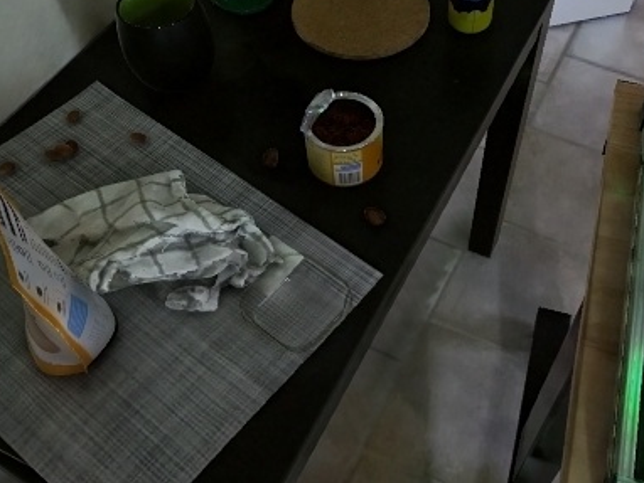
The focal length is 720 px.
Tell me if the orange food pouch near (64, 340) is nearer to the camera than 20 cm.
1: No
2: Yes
1
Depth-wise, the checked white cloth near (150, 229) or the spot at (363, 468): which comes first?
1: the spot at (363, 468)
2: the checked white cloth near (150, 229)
2
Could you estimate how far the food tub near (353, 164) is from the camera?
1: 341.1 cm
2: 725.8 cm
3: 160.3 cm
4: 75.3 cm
4
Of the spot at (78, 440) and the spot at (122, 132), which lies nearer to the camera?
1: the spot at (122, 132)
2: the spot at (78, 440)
2
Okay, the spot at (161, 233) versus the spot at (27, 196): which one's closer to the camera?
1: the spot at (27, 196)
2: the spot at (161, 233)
2
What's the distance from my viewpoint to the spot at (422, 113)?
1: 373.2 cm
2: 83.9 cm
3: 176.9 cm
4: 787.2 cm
2
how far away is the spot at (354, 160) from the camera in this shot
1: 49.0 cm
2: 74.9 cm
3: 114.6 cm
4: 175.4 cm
2
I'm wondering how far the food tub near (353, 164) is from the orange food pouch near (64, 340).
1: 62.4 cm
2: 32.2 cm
2
